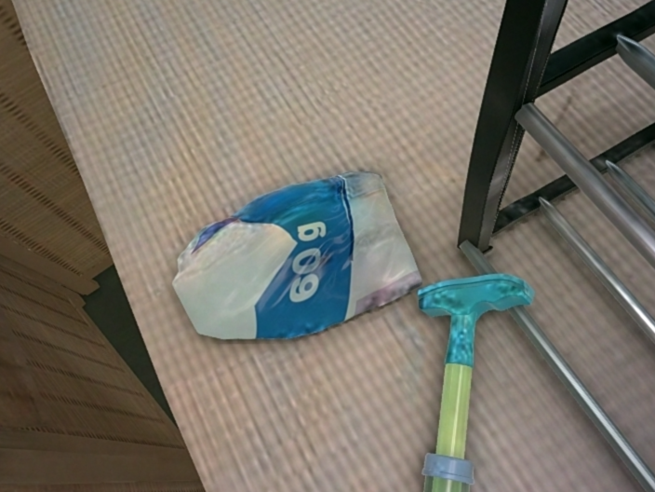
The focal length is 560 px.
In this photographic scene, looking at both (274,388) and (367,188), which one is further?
(367,188)

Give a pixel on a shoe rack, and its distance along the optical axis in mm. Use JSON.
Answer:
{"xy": [528, 21], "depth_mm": 204}

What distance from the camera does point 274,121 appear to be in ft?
1.586

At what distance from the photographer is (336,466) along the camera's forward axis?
367mm

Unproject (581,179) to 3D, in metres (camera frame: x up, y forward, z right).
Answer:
(0.027, 0.233, 0.104)

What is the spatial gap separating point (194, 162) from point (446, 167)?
0.208m

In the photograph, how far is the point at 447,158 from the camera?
45.0 centimetres

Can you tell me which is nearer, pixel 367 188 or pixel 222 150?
pixel 367 188

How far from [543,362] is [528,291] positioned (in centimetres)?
5.9

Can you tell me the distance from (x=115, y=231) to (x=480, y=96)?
32.0cm

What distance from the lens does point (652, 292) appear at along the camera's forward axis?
1.279 ft

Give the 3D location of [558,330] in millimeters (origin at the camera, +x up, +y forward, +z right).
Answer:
(-57, 386, 157)

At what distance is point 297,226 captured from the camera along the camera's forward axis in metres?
0.395

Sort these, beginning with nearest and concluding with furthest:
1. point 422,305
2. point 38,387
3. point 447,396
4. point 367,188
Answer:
point 447,396 < point 422,305 < point 367,188 < point 38,387

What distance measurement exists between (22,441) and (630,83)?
646mm

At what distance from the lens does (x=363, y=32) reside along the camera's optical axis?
0.513 m

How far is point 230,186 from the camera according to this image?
462 mm

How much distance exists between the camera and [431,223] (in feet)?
1.407
